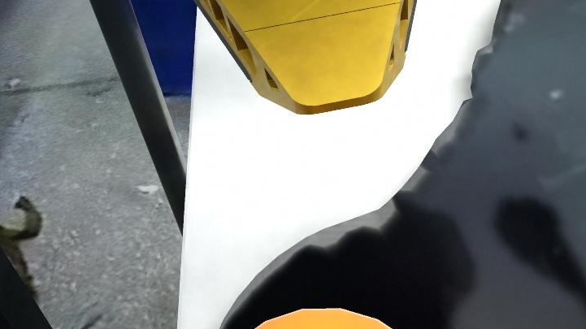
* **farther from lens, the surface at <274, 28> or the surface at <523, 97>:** surface at <523, 97>
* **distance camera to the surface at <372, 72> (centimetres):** 12
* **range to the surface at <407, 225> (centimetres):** 29
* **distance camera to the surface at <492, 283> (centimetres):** 26
